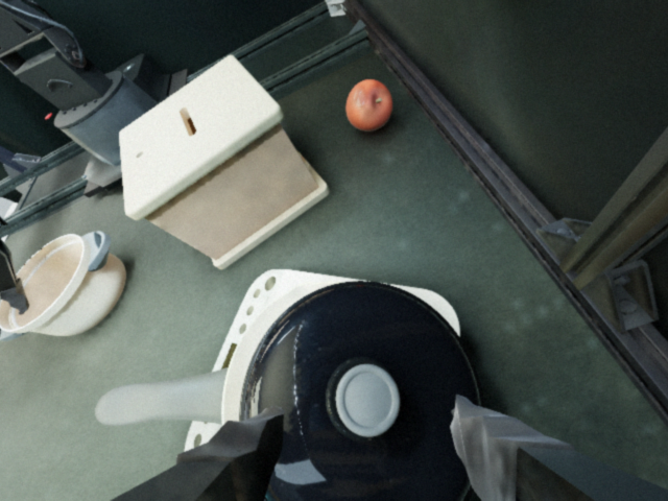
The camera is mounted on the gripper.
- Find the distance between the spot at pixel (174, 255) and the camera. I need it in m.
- 0.348 m
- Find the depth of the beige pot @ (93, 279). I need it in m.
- 0.316 m
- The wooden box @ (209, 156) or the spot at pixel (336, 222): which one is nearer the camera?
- the wooden box @ (209, 156)
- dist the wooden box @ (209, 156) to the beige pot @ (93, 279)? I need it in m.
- 0.219 m
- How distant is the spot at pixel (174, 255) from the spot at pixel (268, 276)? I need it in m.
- 0.173 m
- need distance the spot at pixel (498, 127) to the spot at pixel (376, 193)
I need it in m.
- 0.120 m
